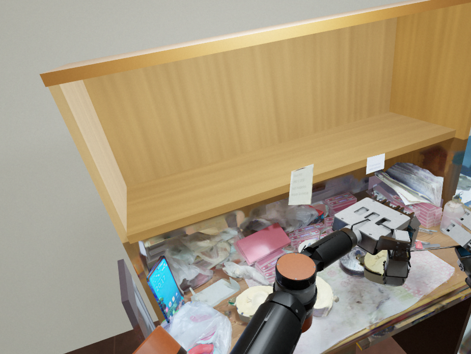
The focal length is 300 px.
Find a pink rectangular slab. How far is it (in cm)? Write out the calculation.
Location: (261, 242)
Edges: (257, 231), (269, 255)
Size in the image = sqrt((269 - 257)^2 + (255 - 231)^2) = 27 px
True size ≈ 7.8 cm
Distance = focal length * true size / size in the image = 300 * 7.8 / 27 = 86.7 cm
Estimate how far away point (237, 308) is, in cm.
68.9
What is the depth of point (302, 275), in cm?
47.2
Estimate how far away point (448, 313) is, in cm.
99.3
